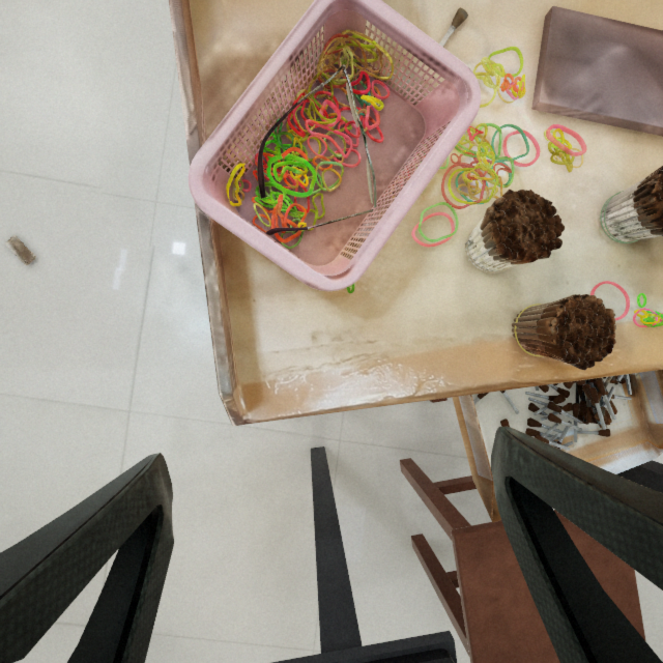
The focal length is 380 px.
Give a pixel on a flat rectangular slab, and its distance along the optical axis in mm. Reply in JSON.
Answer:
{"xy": [605, 88], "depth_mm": 376}

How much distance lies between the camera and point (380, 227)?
31.1 cm

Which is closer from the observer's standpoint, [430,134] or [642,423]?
[430,134]

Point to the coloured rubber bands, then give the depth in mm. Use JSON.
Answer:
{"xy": [481, 156], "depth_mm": 371}

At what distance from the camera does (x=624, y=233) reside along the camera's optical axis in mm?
371

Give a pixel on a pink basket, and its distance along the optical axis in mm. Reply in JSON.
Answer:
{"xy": [316, 254], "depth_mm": 363}

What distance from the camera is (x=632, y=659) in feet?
0.226

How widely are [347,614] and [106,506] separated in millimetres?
461

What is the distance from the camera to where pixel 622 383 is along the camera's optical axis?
58.1 centimetres

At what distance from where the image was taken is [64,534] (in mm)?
60

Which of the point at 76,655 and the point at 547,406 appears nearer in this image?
the point at 76,655

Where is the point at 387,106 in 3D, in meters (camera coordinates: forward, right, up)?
(0.371, 0.056, 0.222)

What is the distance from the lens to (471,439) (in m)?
0.489

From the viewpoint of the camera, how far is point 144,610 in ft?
0.249

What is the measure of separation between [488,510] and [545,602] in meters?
0.462

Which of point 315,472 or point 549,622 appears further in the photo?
point 315,472

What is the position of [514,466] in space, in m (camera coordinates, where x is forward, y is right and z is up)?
(0.088, 0.043, -0.032)

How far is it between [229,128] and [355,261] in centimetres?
14.8

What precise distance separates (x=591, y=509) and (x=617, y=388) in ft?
2.151

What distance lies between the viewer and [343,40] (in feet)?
1.135
